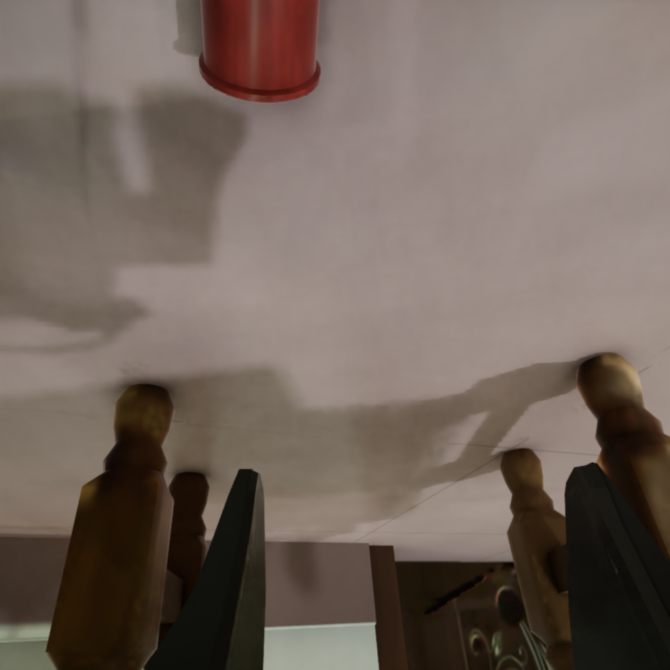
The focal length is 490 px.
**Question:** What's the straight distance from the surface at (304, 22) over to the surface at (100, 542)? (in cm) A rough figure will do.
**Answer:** ~35 cm

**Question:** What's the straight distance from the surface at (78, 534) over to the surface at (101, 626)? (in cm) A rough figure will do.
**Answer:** ~6 cm

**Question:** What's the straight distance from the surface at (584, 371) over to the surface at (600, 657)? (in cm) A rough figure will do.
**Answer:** ~38 cm

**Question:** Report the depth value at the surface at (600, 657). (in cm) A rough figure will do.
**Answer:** ~10 cm

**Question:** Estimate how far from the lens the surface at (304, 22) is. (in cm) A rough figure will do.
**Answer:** ~17 cm

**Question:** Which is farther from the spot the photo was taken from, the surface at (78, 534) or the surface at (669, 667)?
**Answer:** the surface at (78, 534)

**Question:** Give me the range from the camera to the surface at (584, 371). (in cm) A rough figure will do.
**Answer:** ~44 cm

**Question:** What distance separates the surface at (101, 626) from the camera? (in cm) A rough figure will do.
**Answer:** ~32 cm

